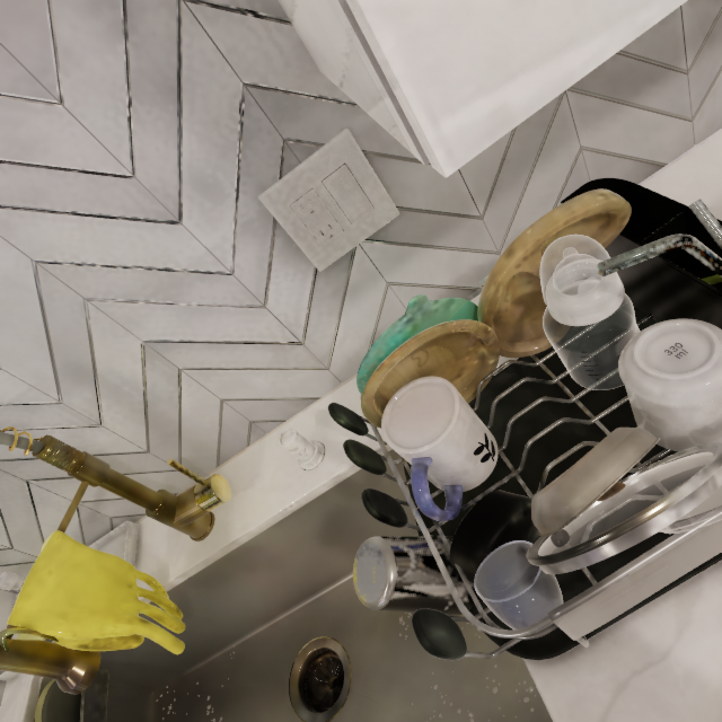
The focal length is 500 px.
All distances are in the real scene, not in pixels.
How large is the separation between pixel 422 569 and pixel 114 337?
18.42 inches

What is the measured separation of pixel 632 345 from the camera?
15.84 inches

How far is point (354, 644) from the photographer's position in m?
0.787

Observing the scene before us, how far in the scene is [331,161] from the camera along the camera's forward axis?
1.842ft

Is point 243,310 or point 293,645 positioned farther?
point 293,645

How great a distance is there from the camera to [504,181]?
640mm

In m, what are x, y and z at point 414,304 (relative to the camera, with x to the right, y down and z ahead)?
(0.050, -0.054, 0.471)

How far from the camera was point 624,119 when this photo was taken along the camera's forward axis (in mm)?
631

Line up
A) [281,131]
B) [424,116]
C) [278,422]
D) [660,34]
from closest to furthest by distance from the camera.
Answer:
[424,116] < [281,131] < [660,34] < [278,422]

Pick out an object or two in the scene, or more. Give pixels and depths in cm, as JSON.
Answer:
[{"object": "yellow rubber glove", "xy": [65, 609], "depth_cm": 54.8}, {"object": "tap", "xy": [183, 509], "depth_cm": 70.4}]

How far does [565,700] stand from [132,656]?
28.53 inches

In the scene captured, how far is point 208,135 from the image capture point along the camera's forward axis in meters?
0.518

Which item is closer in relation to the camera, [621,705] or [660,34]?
[621,705]

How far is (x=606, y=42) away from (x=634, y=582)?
0.330 m

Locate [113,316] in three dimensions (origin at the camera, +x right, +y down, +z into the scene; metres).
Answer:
(-0.304, -0.055, 0.613)

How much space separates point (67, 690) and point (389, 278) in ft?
2.035

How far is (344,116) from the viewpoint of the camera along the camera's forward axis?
1.776ft

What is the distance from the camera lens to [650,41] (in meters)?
0.578
